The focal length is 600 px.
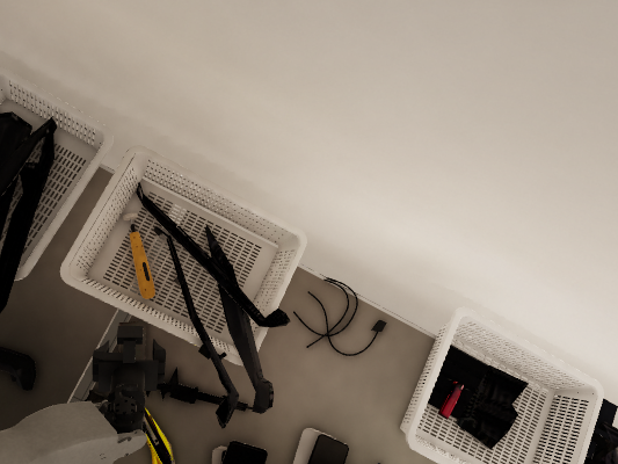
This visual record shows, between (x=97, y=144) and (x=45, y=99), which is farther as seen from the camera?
(x=97, y=144)

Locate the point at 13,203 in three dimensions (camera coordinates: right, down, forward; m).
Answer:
(-0.572, -0.055, 1.135)

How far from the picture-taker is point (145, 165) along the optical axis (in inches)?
46.06

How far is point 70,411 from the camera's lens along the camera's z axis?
0.88 meters

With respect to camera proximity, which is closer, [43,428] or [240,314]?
[43,428]

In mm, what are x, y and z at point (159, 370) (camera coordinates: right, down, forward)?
(-276, 256, 1090)

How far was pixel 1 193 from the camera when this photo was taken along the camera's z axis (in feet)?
3.51

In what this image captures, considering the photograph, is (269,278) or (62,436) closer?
(62,436)

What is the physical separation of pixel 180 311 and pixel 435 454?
1.883 feet

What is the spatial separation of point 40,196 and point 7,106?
0.21 metres

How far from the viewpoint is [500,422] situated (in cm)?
131.7

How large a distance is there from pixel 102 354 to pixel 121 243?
234 mm

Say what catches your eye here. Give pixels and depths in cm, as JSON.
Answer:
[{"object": "white basket", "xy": [108, 222], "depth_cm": 113.6}, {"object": "dark grey bar", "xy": [242, 326], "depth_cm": 112.4}]

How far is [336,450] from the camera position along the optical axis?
1198 mm

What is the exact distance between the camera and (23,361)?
1082 mm

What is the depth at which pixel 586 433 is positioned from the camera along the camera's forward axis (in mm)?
1272

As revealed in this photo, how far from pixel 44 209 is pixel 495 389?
102.4 centimetres

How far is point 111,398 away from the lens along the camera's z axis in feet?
3.24
